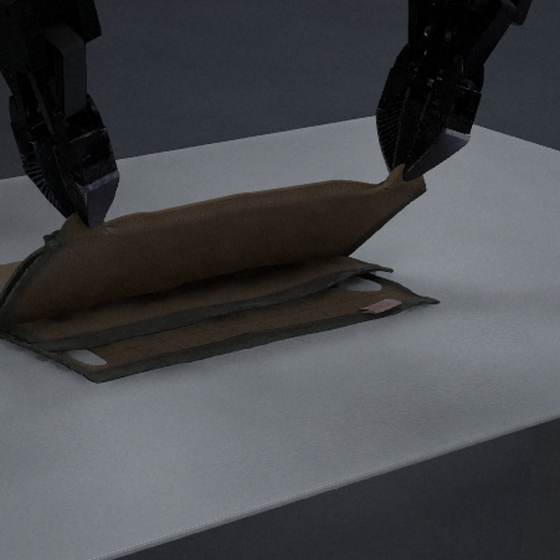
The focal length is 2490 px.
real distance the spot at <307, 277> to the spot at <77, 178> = 0.3 meters
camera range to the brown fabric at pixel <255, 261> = 1.8 meters
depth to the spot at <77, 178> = 1.5 meters
